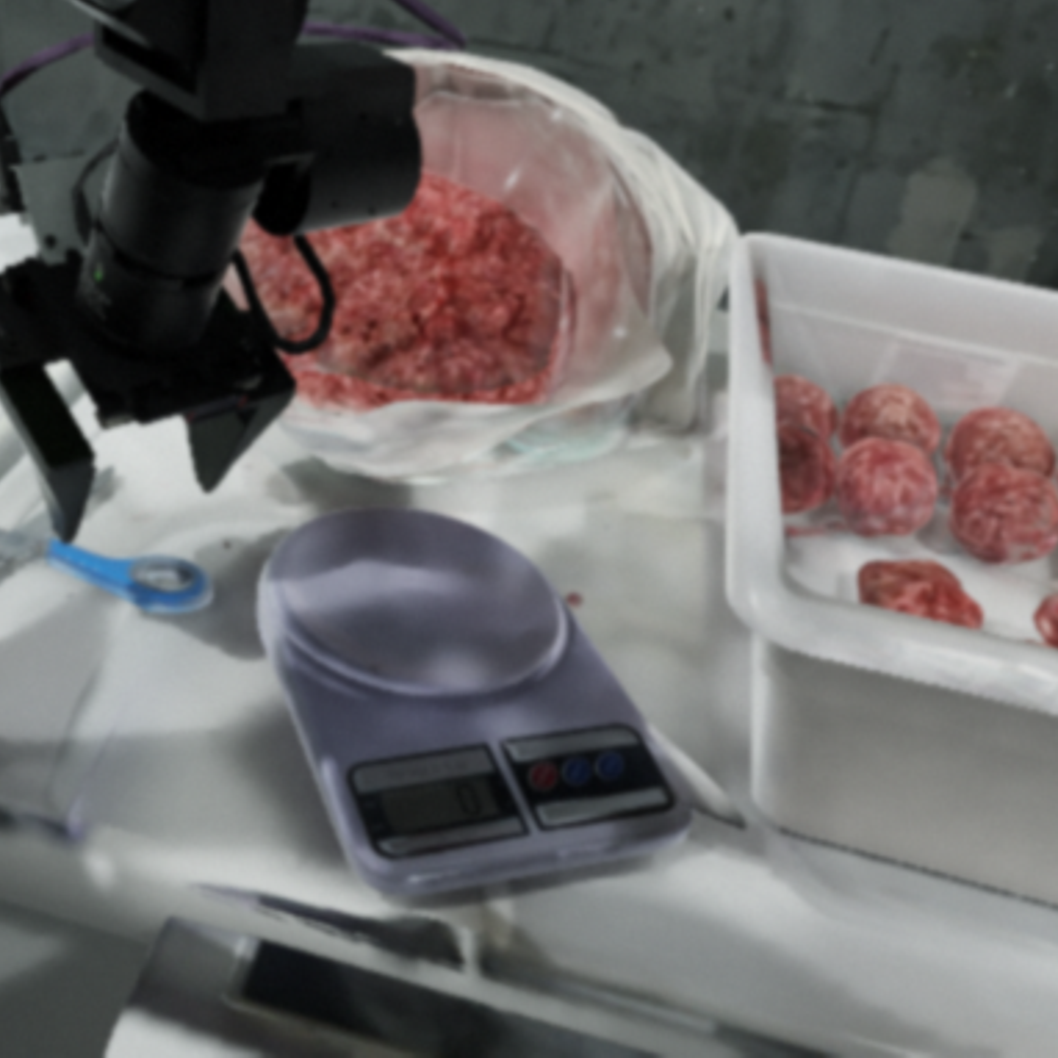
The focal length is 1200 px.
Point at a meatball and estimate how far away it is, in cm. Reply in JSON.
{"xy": [984, 516], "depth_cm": 71.2}
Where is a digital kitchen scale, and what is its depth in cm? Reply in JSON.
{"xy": [447, 751], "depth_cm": 52.0}
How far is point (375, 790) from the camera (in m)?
0.50
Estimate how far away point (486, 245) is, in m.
0.76
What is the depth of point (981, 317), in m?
0.78
